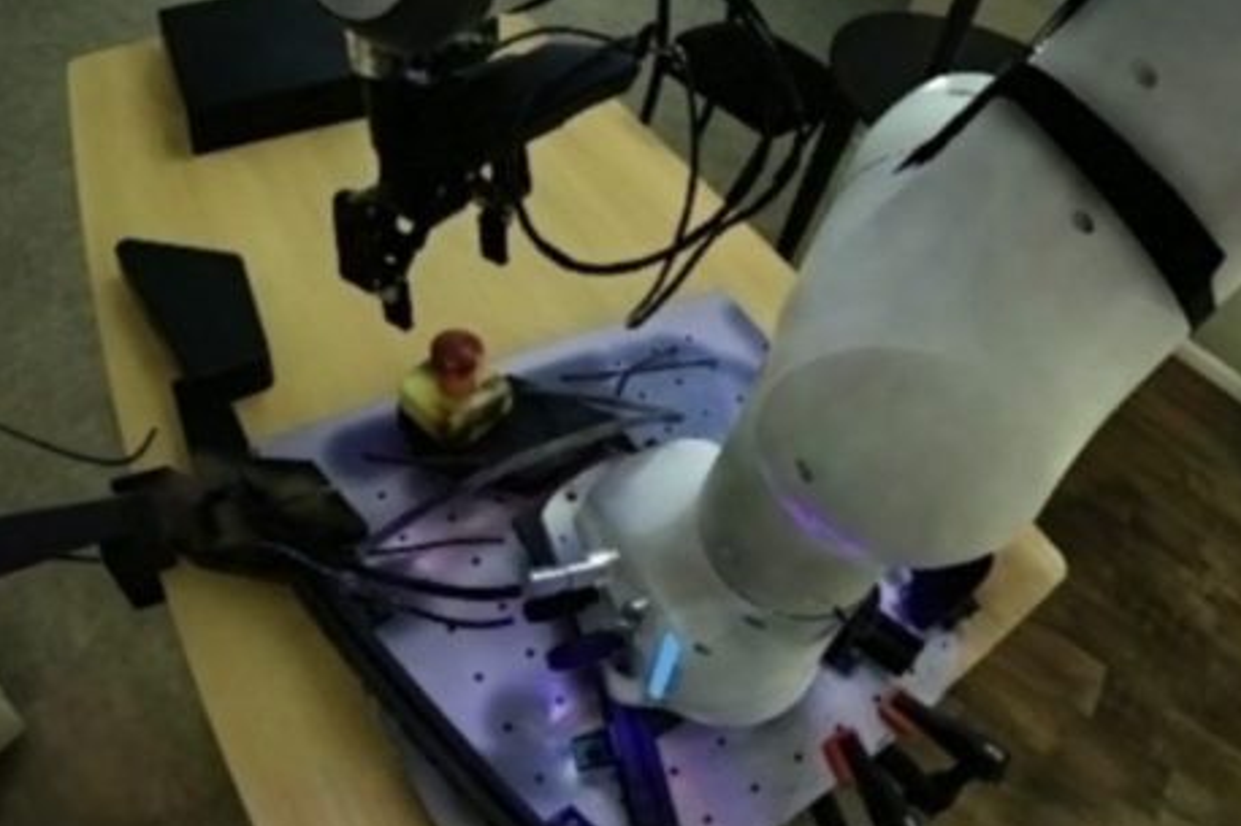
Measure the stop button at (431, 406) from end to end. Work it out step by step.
Actual span ≈ 8.7 cm
Opposite edges: (401, 429), (487, 365)
Span in pixels = sqrt((487 - 401)^2 + (429 - 365)^2) = 107 px
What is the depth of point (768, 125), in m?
0.334
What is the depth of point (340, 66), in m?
0.919
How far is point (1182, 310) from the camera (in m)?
0.211
